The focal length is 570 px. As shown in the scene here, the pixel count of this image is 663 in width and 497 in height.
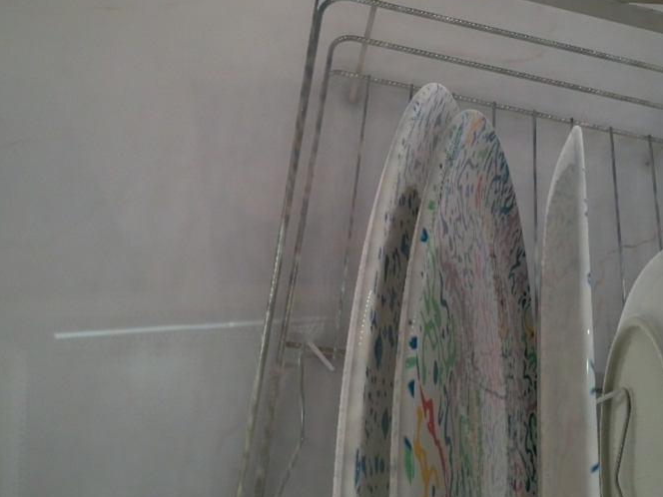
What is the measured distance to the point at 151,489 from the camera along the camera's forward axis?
30.6 centimetres

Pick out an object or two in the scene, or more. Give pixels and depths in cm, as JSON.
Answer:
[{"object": "silver wire dish rack", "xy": [242, 473], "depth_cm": 20.7}]

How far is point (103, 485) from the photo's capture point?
0.304 metres

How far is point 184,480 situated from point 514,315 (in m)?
0.200

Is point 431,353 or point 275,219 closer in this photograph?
point 431,353

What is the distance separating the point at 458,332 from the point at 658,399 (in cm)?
9.7

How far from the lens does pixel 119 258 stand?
35.2 cm

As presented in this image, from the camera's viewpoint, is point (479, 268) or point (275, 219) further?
point (275, 219)

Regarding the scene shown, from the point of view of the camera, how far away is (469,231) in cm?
21.8

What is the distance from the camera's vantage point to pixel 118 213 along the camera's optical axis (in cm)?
36.3

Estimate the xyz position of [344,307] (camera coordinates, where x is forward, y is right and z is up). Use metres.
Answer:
(0.361, 0.009, -0.038)

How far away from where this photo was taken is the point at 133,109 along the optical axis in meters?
0.393

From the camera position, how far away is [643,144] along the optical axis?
44.9cm

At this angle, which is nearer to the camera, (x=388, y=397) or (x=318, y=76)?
(x=388, y=397)

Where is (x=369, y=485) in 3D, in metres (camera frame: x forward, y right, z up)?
(0.132, 0.009, -0.055)

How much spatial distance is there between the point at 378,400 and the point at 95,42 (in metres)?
0.369

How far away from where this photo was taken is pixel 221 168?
38.6 centimetres

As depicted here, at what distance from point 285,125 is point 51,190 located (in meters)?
0.156
